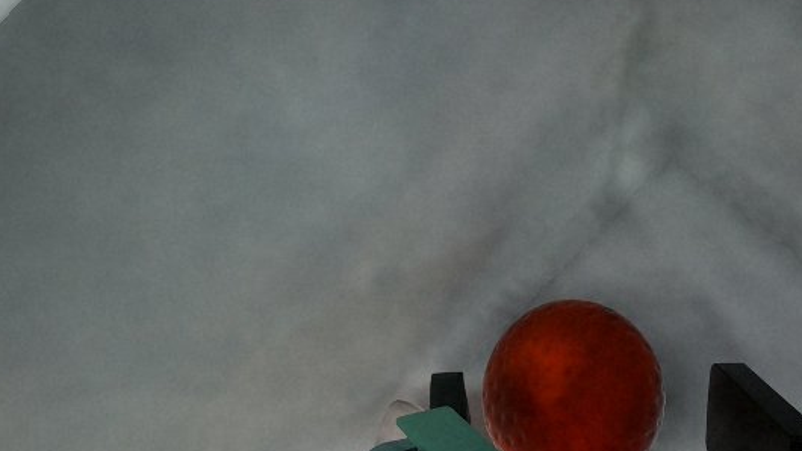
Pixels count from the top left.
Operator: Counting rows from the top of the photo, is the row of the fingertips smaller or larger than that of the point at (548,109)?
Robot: Larger
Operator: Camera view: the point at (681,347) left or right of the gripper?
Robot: Right
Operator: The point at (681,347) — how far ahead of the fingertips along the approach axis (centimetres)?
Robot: Approx. 3.6 centimetres
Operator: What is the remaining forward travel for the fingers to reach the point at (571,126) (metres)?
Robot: Approx. 0.022 metres
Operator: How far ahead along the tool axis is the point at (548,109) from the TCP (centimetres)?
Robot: Approx. 1.2 centimetres
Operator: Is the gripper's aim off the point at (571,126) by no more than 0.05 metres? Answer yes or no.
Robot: No
